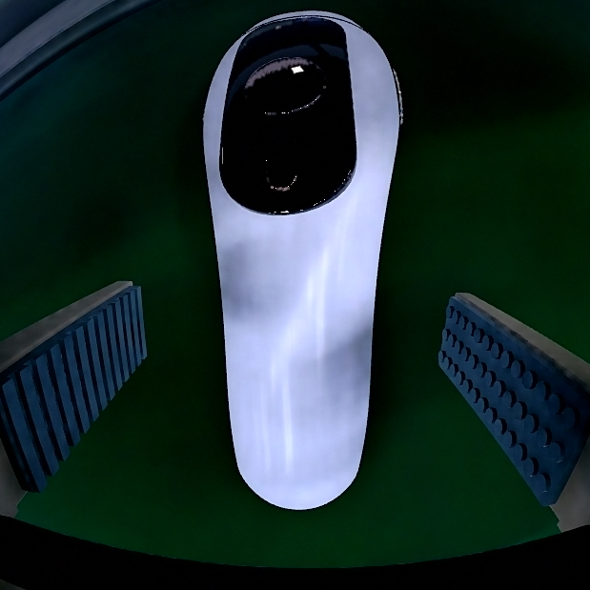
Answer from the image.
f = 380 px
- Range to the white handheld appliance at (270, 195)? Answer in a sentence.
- Along the camera's viewing axis, the white handheld appliance at (270, 195) is 97 mm out.
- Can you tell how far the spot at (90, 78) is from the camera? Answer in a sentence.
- The camera is separated from the spot at (90, 78) by 214 mm.
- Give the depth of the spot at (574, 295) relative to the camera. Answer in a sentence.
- The camera sees the spot at (574, 295) at a depth of 128 mm.
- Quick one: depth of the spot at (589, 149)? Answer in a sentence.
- The camera is separated from the spot at (589, 149) by 141 mm.
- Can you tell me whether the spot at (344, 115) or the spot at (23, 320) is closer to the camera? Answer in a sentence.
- The spot at (344, 115) and the spot at (23, 320) differ in depth, and the closer of them is the spot at (344, 115).
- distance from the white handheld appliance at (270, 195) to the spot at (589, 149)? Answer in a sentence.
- The spot at (589, 149) lies at a distance from the white handheld appliance at (270, 195) of about 169 mm.
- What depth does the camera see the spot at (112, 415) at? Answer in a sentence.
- The depth of the spot at (112, 415) is 149 mm.
